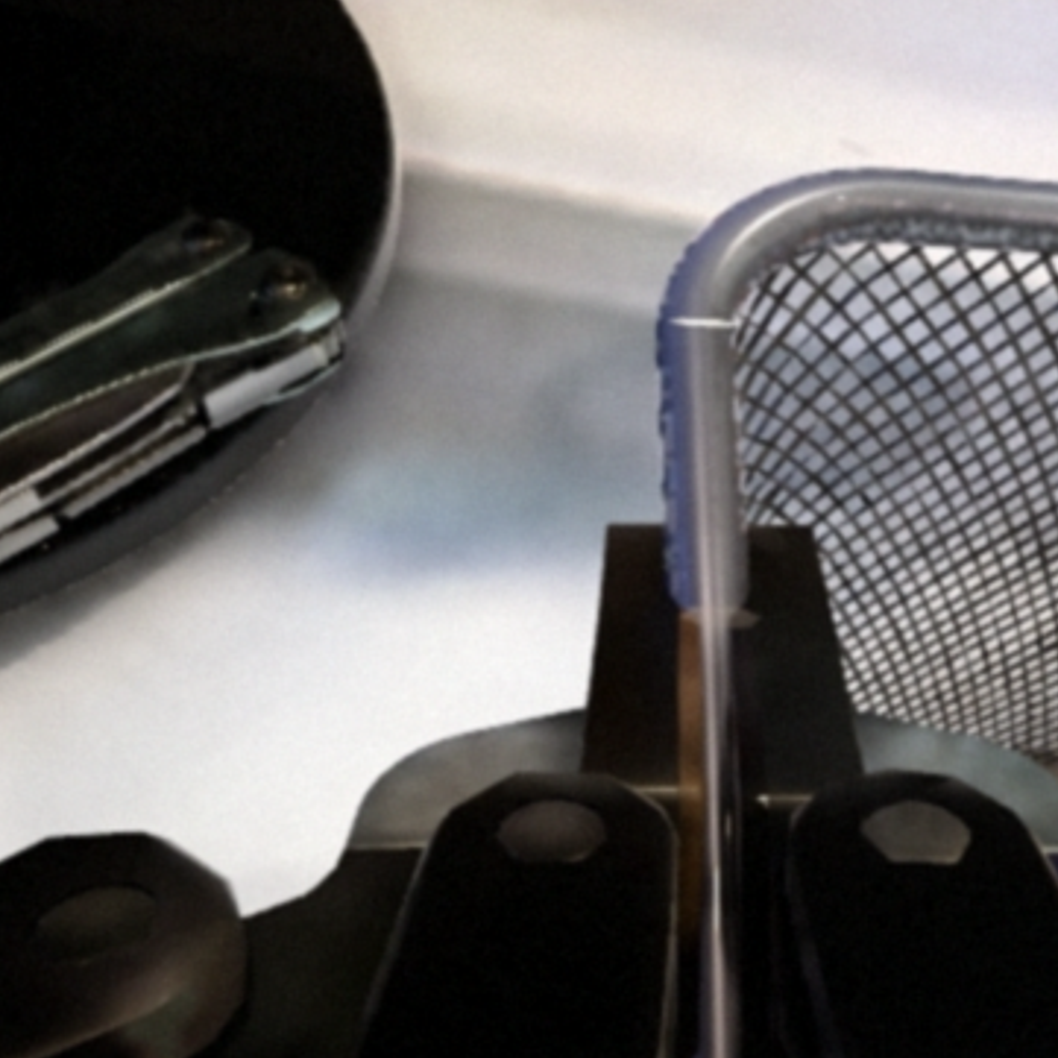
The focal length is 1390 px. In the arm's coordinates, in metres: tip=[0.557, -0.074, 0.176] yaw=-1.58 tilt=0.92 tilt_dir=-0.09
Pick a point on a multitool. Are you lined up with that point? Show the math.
Multitool: pixel (153, 379)
Where the gripper would land if lowered straight down: (615, 934)
Error right in the image: about -0.069 m
Error up in the image: about 0.066 m
Image right, in the arm's axes = (cos(yaw), sin(yaw)) = (cos(-1.58), sin(-1.58)) = (-0.009, -1.000)
Image up, in the arm's axes = (-sin(yaw), cos(yaw)) = (1.000, -0.009)
Move = error right * image right + error up * image up = -0.069 * (-0.009, -1.000) + 0.066 * (1.000, -0.009) = (0.067, 0.068) m
Goal = tip + move = (0.557, -0.074) + (0.067, 0.068) = (0.624, -0.006) m
Length of the move = sqrt(0.067^2 + 0.068^2) = 0.095 m
Lined up (within 0.02 m)? 0.095 >= 0.02, so no
